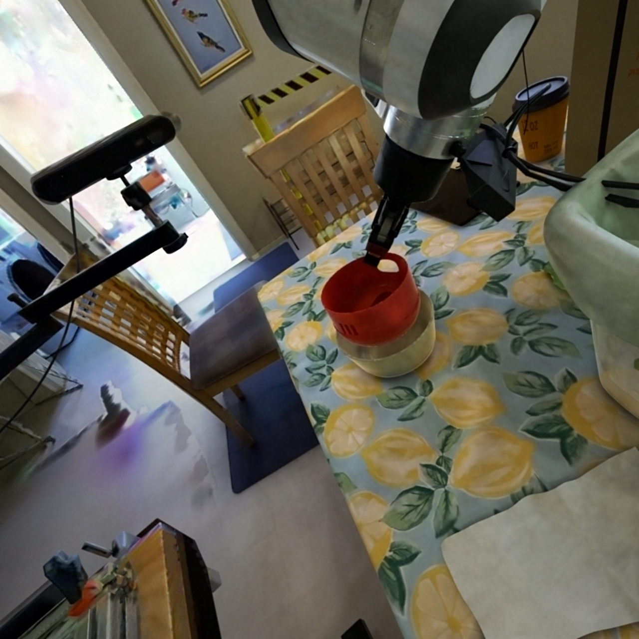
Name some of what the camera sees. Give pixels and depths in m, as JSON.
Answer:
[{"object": "chair", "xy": [229, 360], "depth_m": 1.247}, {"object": "red cylinder", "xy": [371, 292], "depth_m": 0.520}]

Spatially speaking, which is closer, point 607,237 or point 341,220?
point 607,237

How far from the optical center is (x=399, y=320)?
42.9 centimetres

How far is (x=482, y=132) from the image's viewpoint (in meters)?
0.369

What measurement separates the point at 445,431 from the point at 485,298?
0.221 metres

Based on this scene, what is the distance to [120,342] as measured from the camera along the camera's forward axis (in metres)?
1.079

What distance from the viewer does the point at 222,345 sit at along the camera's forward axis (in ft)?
4.305

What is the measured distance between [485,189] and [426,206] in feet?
1.581

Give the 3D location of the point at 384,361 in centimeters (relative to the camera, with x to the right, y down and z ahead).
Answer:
(8.3, 5.4, 45.4)

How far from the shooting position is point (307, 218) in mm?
1189

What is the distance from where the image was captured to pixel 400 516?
0.376 metres

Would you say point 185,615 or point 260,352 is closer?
point 185,615

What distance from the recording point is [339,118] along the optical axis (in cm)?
114.3

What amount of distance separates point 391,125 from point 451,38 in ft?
0.471

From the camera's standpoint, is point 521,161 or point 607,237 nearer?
point 607,237

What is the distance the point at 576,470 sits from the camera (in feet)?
1.093

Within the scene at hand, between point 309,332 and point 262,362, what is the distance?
653 mm

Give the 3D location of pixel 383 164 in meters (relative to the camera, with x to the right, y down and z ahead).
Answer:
(0.066, -0.160, 0.364)
